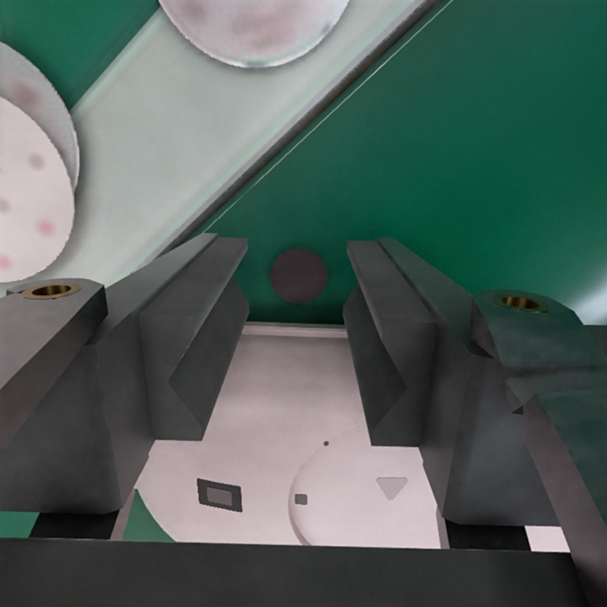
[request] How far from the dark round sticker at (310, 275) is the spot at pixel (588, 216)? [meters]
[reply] Around 0.084 m.
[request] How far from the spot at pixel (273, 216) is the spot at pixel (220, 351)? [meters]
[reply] Around 0.054 m.
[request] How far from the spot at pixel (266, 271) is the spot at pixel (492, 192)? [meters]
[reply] Around 0.071 m.
